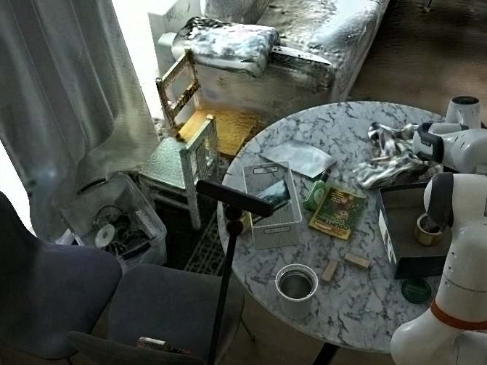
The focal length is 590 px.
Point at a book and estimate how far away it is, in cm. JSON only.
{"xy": [340, 217], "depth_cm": 192.4}
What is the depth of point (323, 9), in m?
3.336
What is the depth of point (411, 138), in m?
2.105
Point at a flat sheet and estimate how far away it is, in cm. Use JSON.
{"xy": [303, 152], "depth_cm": 210.6}
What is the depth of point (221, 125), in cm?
299.6
